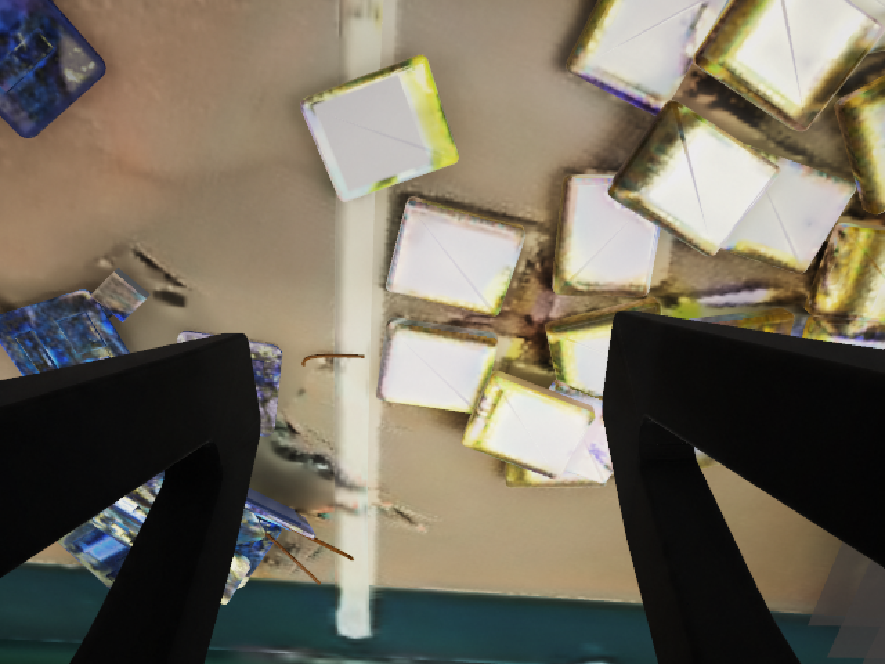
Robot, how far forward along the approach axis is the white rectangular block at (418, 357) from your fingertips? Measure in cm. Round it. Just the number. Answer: 9
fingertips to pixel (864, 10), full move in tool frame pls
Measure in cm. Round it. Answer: right 10, up 4 and forward 9
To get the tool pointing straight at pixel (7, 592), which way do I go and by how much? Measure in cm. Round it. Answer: left 16 and down 15
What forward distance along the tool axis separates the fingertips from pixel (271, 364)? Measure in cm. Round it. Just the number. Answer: 9
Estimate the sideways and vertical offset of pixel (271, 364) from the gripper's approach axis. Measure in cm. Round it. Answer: left 5 and down 5
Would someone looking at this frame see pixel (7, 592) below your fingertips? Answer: yes
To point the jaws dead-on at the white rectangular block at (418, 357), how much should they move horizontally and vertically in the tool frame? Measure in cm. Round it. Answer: left 1 and down 5
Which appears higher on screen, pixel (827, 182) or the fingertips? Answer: pixel (827, 182)
